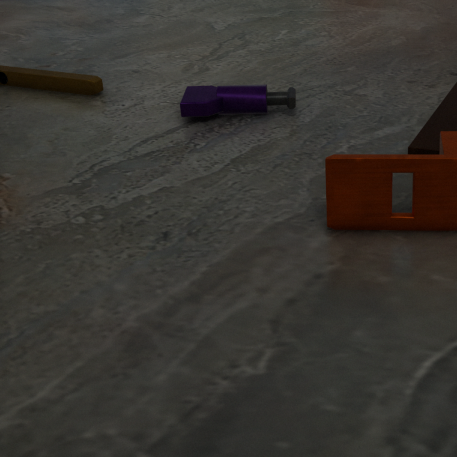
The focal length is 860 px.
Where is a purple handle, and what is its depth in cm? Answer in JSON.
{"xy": [256, 100], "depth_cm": 44.5}
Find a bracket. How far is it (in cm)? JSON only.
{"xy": [437, 184], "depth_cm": 32.0}
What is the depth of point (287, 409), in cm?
23.8
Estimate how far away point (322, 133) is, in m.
0.43
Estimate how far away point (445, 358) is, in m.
0.26
